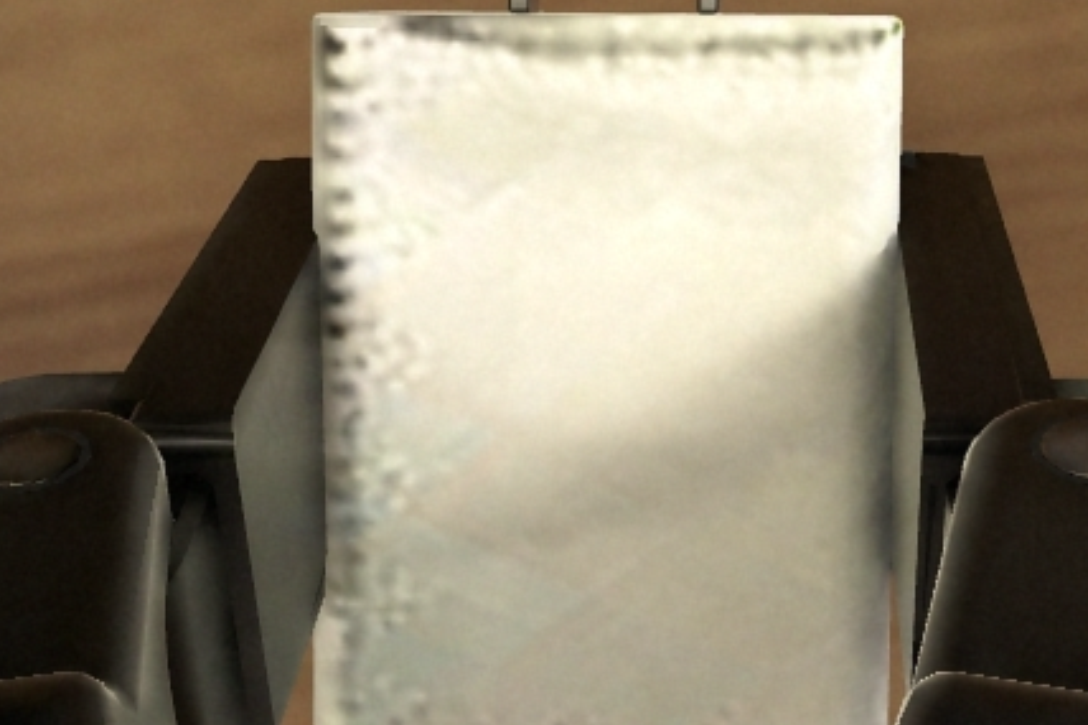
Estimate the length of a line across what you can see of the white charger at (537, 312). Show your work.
Real size ≈ 3.6 cm
Edges: (320, 312), (894, 312)
Size in pixels = 894 - 320 = 574 px
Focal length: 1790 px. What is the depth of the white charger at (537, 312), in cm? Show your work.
Distance from the camera = focal length × real size / size in pixels = 1790 × 3.6 / 574 = 11.2 cm
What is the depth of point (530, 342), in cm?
11.2
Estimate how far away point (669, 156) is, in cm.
11.2
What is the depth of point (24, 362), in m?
0.191
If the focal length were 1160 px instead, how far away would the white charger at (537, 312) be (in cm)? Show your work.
Distance from the camera = focal length × real size / size in pixels = 1160 × 3.6 / 574 = 7.3 cm
